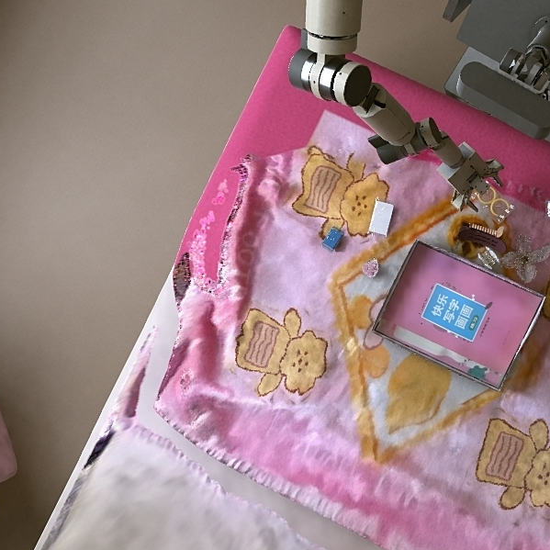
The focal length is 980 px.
Q: distance between the dark purple hair clip located at (499,246) and the white card located at (378,228) in m? Reply in plain English.
About 0.27 meters, straight-line.
I'd like the distance from the camera to the grey box located at (442,251). [m] Reply in plain English.
That's 2.23 meters.
How far is the white card located at (378,228) from where the picture was taken in m? Reply in plain English.
Roughly 2.26 meters.
